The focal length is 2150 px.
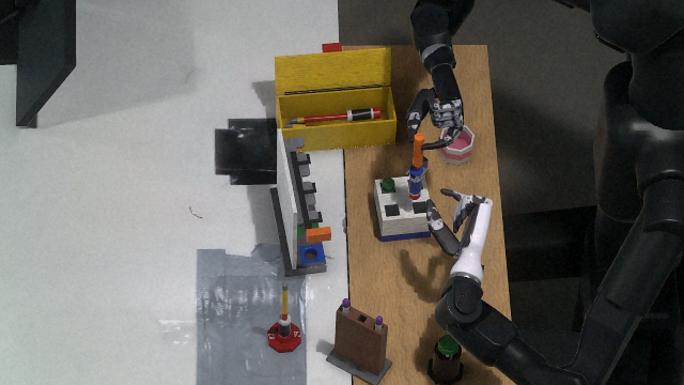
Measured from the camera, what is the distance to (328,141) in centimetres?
392.8

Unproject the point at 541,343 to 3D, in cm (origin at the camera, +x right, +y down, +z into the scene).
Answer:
(36.4, 27.6, 392.3)

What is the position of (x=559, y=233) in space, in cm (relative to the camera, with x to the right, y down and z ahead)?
(41.2, 7.8, 406.8)

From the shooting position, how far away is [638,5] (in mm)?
3215

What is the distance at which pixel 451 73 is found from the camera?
3624 millimetres

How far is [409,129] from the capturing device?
3.634 m

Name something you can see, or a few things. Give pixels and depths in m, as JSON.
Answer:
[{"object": "red stick", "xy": [356, 117], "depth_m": 3.969}, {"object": "dark brown holder", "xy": [363, 356], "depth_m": 3.640}, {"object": "rack", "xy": [296, 194], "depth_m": 3.688}, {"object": "rod", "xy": [286, 321], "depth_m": 3.654}, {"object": "bin", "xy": [330, 93], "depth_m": 3.937}]

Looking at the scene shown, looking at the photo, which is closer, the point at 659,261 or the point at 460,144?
the point at 659,261

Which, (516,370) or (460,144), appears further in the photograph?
(460,144)

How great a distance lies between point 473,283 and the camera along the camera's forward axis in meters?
3.523

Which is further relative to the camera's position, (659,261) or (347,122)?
(347,122)

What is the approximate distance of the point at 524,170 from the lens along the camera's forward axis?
485.5cm

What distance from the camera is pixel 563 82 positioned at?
16.420 ft

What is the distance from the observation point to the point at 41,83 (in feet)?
12.793

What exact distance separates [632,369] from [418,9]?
29.98 inches

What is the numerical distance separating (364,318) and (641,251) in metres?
0.485

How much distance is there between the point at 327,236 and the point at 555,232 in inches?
24.13

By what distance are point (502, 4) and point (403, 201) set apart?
4.723 feet
